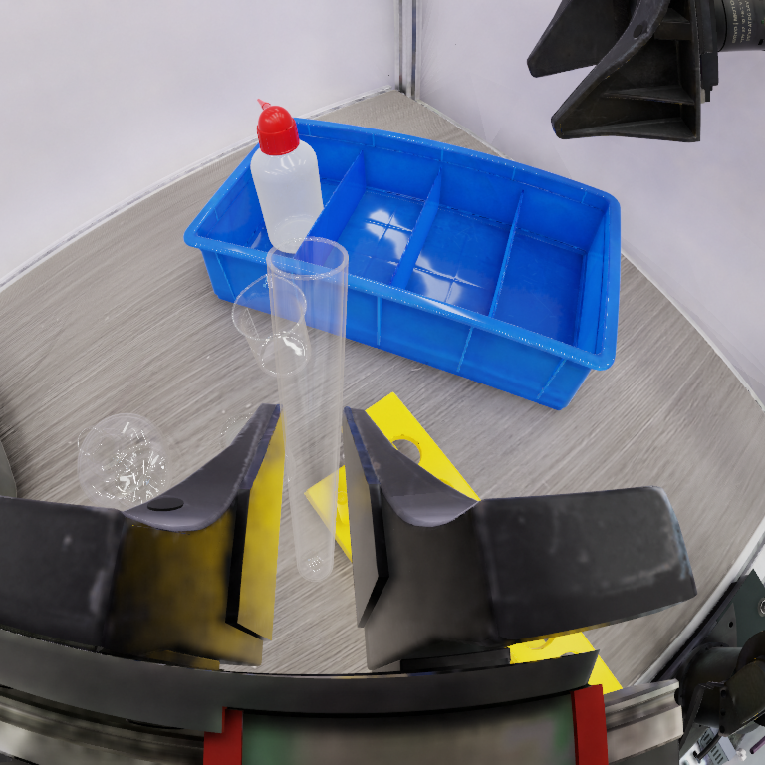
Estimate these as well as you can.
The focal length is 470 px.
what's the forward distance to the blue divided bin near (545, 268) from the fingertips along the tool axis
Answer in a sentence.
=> Along where the gripper points, the separation between its tips and the blue divided bin near (545, 268) is 254 mm.
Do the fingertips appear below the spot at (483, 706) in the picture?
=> No.
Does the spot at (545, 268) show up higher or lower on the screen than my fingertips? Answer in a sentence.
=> The spot at (545, 268) is higher in the frame.
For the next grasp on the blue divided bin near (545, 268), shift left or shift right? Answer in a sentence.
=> For alignment with the blue divided bin near (545, 268), the direction of travel is right.
